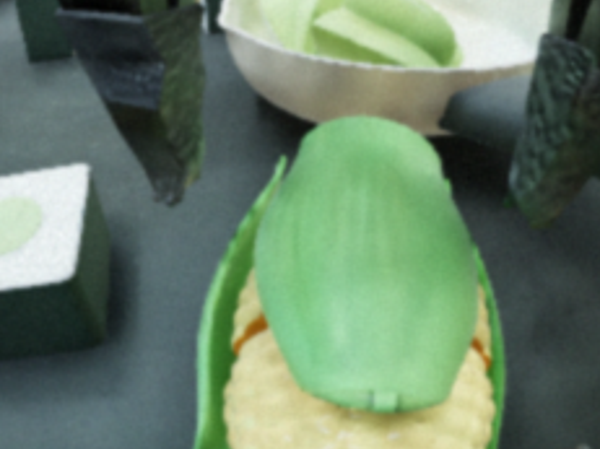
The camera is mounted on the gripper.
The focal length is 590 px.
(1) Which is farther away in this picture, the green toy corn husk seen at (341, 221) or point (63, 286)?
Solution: Looks like point (63, 286).
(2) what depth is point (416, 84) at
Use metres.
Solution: That's 0.140 m.
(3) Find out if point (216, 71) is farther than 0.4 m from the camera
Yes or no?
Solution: no
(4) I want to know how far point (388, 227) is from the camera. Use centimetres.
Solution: Around 7.4 cm.
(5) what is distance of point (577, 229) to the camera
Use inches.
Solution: Looks like 5.5 in.
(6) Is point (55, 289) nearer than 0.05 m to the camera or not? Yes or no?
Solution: no
